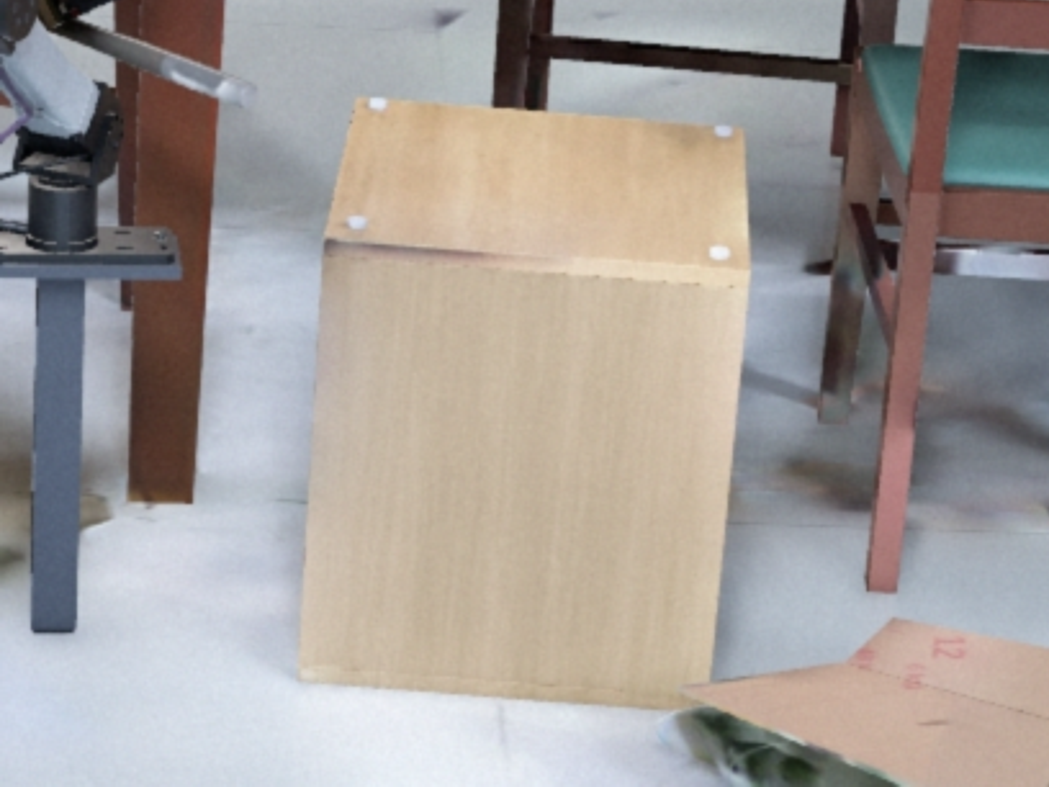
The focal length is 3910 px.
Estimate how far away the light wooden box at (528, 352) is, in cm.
375.6
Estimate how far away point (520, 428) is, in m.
3.485
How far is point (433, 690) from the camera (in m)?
3.578
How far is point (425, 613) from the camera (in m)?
3.551
